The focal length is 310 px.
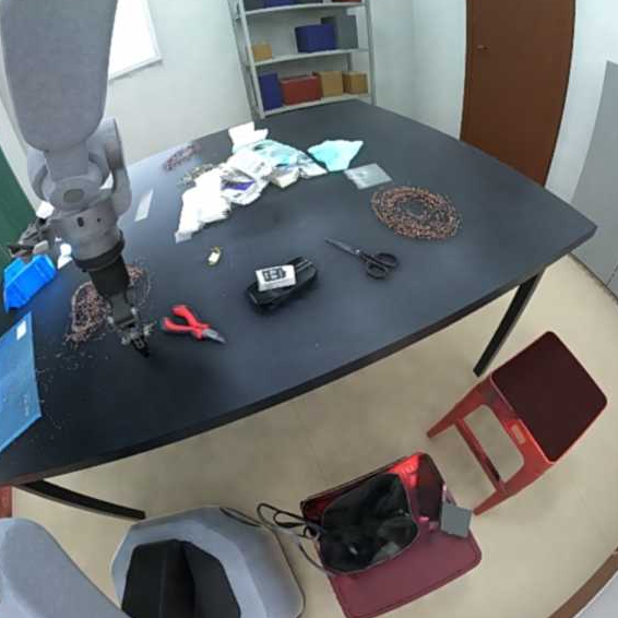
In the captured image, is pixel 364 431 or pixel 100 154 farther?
pixel 364 431

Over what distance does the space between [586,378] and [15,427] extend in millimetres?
1257

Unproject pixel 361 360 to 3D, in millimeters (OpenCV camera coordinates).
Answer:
(69, 68, 404)

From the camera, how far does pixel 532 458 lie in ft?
1.722

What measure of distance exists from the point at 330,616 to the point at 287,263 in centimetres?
104.6

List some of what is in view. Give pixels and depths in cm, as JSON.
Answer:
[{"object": "black case", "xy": [307, 277], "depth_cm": 47.0}, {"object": "small grey square", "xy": [449, 524], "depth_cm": 44.2}, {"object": "red stool", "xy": [533, 404], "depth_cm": 57.2}, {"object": "black bag", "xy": [366, 532], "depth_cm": 45.3}, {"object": "turquoise bag", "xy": [332, 153], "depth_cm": 80.4}]

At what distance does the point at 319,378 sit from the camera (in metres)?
0.391

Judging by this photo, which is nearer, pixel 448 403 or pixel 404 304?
pixel 404 304

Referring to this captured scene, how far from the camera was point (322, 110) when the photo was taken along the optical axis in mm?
1163

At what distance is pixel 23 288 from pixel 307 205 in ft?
2.463

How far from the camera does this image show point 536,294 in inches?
52.27

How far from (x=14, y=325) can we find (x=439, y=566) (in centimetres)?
105.5

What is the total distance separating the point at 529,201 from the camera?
1.933 ft

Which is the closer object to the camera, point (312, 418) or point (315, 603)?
point (315, 603)

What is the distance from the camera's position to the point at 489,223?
0.546 meters

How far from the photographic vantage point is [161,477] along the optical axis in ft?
3.256

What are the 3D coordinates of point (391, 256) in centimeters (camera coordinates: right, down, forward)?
(13.7, -8.8, 50.4)

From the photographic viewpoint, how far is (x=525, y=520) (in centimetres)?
72.4
